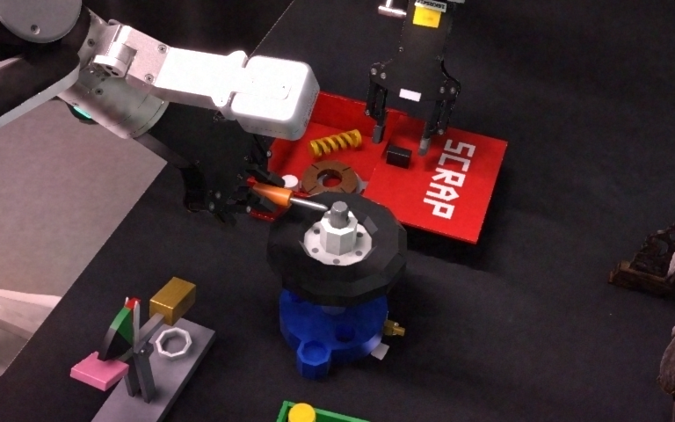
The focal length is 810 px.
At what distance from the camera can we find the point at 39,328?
0.737 m

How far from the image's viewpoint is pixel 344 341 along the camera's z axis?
0.735m

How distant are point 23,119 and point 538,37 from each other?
144.2cm

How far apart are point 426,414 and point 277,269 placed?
18.2cm

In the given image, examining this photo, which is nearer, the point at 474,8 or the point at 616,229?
the point at 616,229

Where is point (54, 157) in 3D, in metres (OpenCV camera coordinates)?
(-0.686, -0.129, 1.972)

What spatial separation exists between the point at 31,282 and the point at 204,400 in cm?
114.0

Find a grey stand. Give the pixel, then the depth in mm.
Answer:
[151, 375], 661 mm

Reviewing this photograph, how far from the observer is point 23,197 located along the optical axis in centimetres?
187.5

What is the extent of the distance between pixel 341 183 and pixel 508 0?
1.580ft

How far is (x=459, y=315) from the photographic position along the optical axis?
2.522 feet

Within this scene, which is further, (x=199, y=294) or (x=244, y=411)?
(x=199, y=294)

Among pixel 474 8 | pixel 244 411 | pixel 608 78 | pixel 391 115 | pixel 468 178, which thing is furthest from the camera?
pixel 474 8

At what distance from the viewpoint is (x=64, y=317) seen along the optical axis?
74.7cm

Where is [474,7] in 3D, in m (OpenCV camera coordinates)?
(0.193, -0.288, 1.148)

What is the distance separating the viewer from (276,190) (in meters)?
0.660

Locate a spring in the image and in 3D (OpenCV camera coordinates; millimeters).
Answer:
[314,148], at (-25, -69, 888)

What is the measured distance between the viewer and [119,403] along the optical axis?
26.54 inches

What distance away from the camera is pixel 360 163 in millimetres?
900
